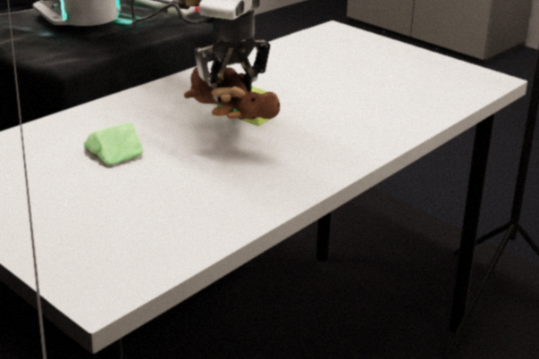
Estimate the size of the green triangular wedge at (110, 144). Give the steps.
Real size ~ 9.0 cm
Opposite edges: (91, 151), (138, 135)
Size in pixels = sqrt((138 - 91)**2 + (151 - 135)**2) = 50 px
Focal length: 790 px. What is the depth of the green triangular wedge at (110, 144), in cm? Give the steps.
Distance from the camera = focal length * real size / size in pixels = 790 * 9.0 / 50 = 142.2 cm
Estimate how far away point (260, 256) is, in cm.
243.9
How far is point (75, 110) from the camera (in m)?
1.631
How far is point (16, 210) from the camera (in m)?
1.282
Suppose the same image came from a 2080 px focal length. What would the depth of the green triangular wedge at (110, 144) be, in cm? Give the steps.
Distance from the camera = focal length * real size / size in pixels = 2080 * 9.0 / 50 = 374.4 cm
